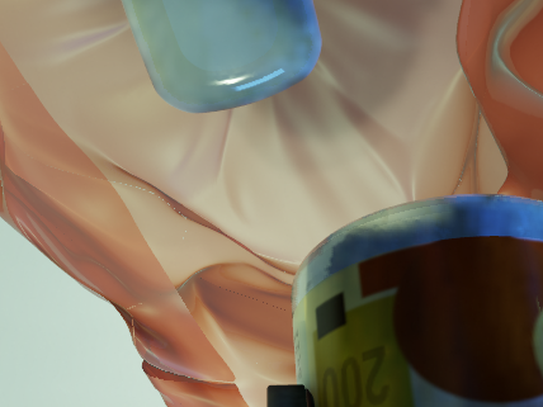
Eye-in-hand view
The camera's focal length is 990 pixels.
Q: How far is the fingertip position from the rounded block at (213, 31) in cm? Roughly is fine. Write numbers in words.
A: Ten centimetres
